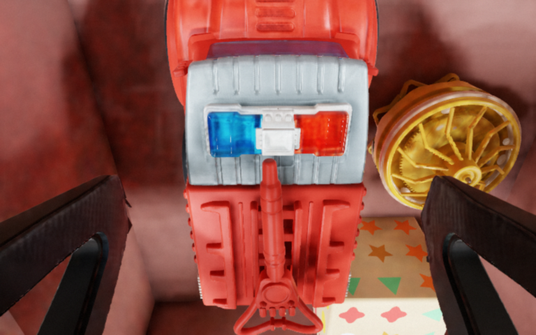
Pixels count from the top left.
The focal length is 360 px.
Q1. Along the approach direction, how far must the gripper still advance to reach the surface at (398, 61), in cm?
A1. About 6.8 centimetres, forward only.

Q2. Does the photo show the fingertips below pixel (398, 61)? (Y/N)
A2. Y.

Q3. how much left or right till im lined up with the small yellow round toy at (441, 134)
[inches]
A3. 2.3 inches to the right, more or less.

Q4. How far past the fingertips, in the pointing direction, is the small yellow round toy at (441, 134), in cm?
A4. 4.3 centimetres more.

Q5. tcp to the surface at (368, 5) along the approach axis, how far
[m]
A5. About 0.028 metres.

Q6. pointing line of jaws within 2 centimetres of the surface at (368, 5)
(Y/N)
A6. N

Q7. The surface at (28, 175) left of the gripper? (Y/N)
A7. Y

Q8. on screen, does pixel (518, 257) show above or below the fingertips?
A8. In the image, pixel (518, 257) is below the fingertips.

